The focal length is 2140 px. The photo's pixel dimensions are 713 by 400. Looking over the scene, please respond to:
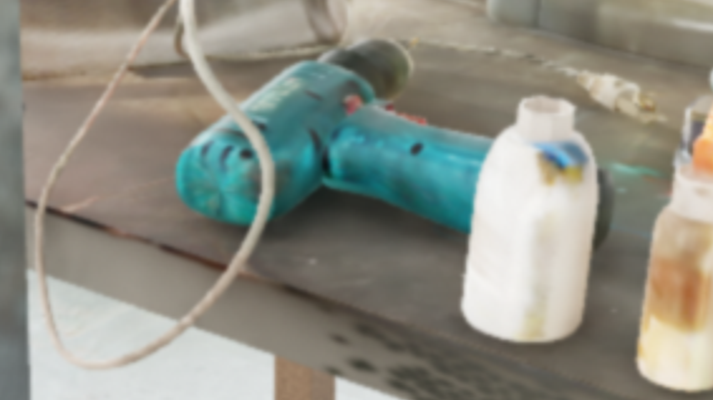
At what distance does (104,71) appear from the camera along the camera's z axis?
45.27 inches

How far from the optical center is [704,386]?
0.84 metres

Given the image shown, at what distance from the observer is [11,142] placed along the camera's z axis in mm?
636

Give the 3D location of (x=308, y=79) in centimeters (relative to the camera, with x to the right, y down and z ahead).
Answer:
(-2.3, -5.7, 101.3)

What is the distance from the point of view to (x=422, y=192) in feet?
3.13

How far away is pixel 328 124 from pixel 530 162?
0.540 ft

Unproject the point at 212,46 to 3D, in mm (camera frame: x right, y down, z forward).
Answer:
(-79, -84, 1169)

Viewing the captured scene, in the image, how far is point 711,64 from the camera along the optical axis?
3.867ft

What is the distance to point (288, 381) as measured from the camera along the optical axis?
6.211 feet

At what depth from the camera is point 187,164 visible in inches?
37.65

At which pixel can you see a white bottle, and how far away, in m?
(525, 184), 0.846 m

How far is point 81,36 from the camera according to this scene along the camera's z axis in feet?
3.73
